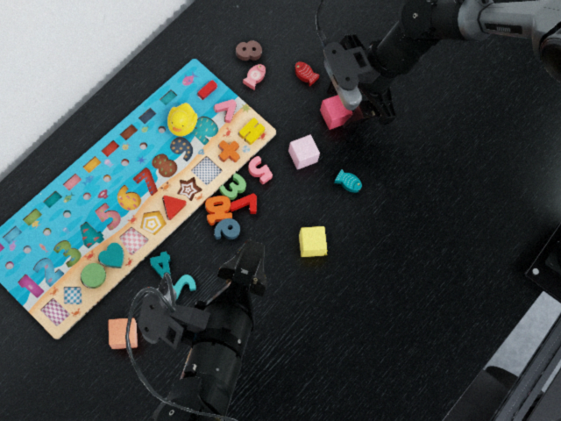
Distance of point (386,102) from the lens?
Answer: 1.2 meters.
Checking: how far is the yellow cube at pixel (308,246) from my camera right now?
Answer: 1.2 meters.
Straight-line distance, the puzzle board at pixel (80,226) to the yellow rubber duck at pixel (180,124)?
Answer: 0.2 meters.
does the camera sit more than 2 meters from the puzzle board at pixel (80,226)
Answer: No.
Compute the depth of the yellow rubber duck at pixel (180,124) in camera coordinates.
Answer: 1.3 meters.
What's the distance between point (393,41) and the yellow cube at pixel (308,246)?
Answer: 0.3 meters.
